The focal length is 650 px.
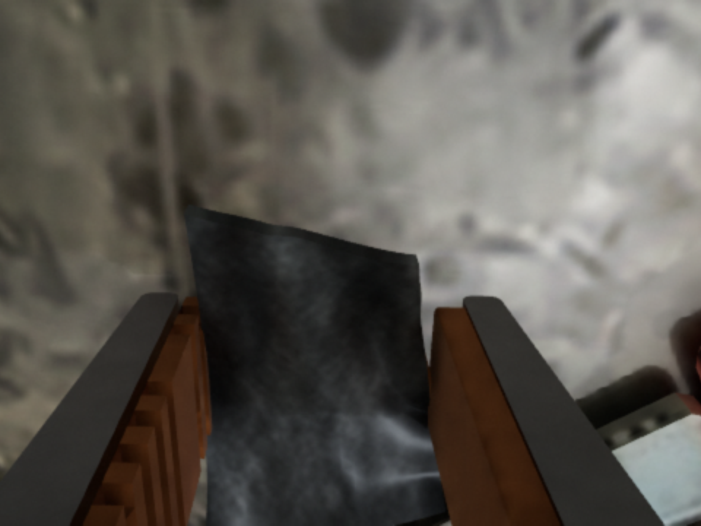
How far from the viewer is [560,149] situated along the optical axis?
0.299ft

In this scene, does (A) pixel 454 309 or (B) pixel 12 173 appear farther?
(B) pixel 12 173

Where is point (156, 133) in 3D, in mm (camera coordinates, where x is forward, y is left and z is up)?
(88, 27, 18)

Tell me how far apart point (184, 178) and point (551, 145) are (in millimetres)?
51

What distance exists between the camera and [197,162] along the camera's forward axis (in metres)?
0.090

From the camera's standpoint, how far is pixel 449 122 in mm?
89

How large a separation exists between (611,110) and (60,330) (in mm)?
86

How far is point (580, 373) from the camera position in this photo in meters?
0.105

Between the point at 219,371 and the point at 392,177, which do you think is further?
the point at 392,177

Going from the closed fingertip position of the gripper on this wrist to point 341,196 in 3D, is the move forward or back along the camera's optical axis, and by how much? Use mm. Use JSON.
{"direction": "forward", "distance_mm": 21}

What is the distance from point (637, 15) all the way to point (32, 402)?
0.346 ft

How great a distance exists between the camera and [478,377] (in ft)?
0.186

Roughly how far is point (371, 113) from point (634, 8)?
3.5 cm

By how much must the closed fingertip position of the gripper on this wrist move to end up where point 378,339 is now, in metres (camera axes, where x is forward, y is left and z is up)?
(-0.004, -0.006, 0.003)

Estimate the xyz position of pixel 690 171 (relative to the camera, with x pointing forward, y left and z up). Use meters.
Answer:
(0.093, -0.047, 0.013)

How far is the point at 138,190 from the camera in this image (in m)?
0.091

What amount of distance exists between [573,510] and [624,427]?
6.6 centimetres

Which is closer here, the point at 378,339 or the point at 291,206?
the point at 378,339

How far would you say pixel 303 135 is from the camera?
0.089m

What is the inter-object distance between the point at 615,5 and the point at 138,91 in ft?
0.205

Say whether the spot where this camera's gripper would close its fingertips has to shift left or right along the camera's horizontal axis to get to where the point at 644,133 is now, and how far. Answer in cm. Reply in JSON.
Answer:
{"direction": "right", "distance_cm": 4.3}

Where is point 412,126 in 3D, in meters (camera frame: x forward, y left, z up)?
(0.089, -0.008, 0.019)

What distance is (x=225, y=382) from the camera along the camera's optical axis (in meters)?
0.071

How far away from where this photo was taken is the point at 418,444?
7.3 centimetres

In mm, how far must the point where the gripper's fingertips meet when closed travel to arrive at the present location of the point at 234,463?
16
